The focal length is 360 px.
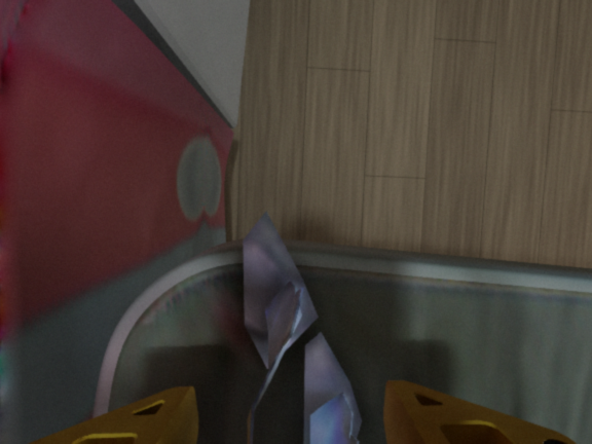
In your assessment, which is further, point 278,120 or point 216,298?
point 278,120

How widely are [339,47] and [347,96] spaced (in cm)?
11.3

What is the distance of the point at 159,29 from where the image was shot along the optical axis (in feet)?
1.159

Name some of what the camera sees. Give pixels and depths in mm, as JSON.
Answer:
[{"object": "paper crane", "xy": [324, 375], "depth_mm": 122}]

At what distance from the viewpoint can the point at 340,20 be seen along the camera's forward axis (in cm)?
83.2

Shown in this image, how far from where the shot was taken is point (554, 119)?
858 mm

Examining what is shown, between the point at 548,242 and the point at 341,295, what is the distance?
97.6cm

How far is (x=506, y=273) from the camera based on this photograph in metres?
0.122

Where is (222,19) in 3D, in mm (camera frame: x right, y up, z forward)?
(-119, 331, 584)

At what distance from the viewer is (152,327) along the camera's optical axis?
0.122 m

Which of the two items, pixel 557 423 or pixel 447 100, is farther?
pixel 447 100

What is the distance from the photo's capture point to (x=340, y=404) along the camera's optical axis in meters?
0.118

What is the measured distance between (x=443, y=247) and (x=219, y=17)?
0.691 meters

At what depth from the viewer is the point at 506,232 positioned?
87.5cm

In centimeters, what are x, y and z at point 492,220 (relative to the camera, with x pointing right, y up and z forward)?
(48.8, 0.4, 87.2)

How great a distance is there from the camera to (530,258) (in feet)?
2.888

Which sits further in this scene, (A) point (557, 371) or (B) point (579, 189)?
(B) point (579, 189)

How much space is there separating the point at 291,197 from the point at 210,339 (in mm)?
742
